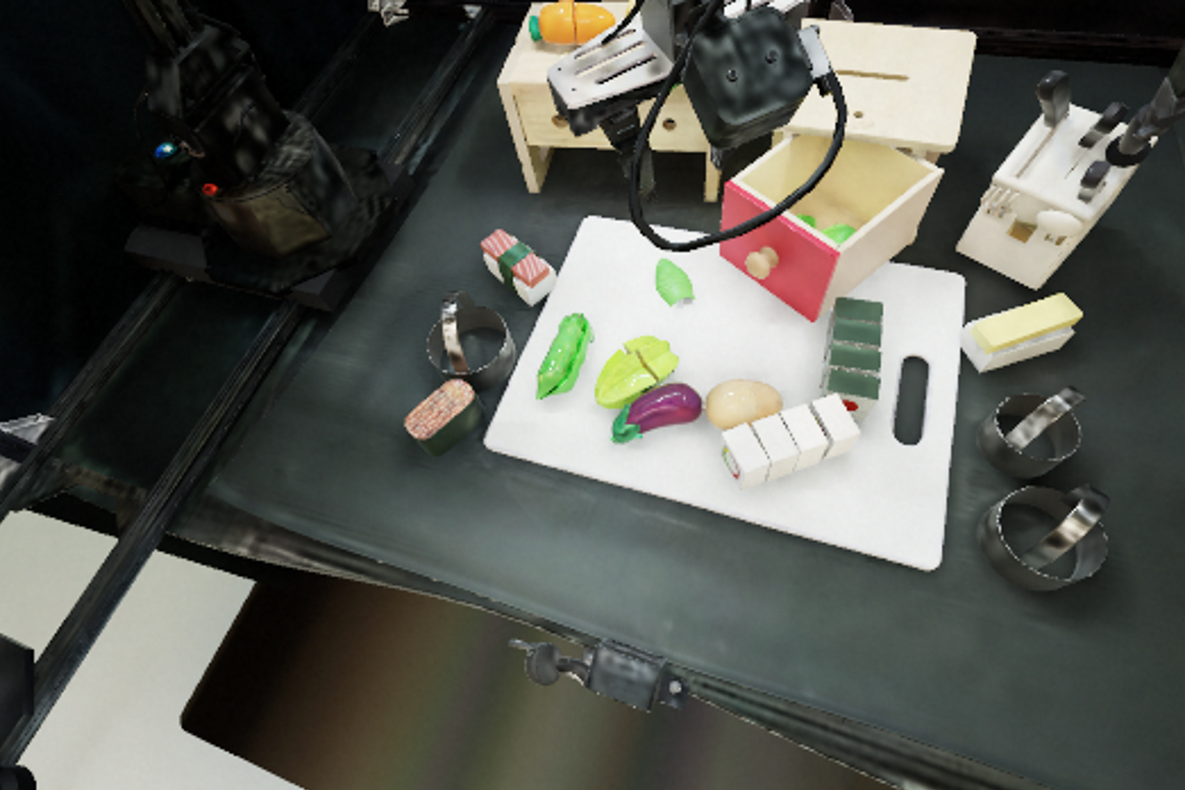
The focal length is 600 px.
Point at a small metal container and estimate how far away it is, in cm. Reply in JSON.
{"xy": [1024, 432], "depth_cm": 41.1}
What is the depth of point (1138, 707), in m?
0.37
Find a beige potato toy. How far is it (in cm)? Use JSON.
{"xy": [720, 405], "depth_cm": 45.5}
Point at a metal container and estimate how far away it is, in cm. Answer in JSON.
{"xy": [1079, 525], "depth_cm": 35.6}
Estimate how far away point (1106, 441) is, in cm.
45.2
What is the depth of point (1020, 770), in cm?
36.5
